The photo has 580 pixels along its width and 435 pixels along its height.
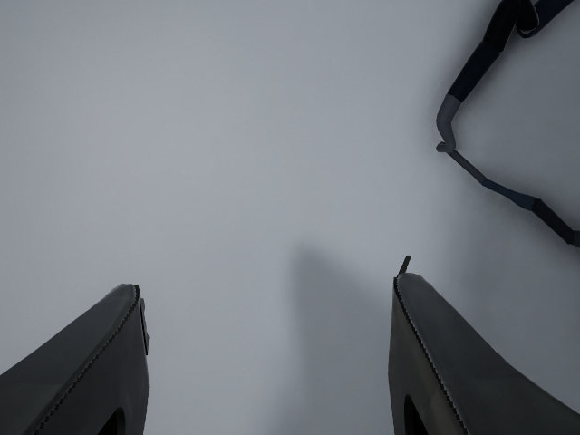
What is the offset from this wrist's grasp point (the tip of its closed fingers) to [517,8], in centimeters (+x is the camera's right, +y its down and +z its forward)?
(5.9, -6.5, 6.9)

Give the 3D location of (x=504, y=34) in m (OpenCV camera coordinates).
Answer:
(0.053, -0.045, 0.187)

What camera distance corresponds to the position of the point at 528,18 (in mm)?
186

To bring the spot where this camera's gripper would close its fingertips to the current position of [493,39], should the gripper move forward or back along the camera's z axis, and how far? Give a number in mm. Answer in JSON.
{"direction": "forward", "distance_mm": 71}

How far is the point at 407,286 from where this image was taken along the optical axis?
0.346ft

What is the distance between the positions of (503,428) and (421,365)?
0.065 ft

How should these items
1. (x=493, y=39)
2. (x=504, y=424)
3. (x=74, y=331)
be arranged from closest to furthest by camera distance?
(x=504, y=424) → (x=74, y=331) → (x=493, y=39)

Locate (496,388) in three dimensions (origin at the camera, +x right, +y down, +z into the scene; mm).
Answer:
(20, 17, 75)

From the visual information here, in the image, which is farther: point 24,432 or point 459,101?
point 459,101

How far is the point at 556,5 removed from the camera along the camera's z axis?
189 mm

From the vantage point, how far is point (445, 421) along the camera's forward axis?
0.076m

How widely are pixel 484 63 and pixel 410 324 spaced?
11.3 cm

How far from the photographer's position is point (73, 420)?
0.080m

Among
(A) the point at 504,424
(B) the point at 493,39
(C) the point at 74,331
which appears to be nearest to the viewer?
(A) the point at 504,424

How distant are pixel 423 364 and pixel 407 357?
0.035 ft

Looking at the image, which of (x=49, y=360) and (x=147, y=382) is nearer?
(x=49, y=360)

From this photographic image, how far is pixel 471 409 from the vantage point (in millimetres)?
71

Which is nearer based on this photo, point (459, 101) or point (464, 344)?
point (464, 344)

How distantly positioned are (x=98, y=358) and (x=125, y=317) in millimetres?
13

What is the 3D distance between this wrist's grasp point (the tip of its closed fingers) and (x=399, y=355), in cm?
2.3

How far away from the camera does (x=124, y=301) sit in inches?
4.15

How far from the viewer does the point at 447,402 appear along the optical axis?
75mm

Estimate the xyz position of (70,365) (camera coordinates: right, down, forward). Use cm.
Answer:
(-2.4, 1.6, 8.4)

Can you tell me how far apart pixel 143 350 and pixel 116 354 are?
0.016m

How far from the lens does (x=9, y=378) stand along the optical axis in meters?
0.081

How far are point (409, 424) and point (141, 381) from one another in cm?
3.8

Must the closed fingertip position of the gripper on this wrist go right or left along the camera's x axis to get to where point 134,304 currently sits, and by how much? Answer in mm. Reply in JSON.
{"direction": "left", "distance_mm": 18}
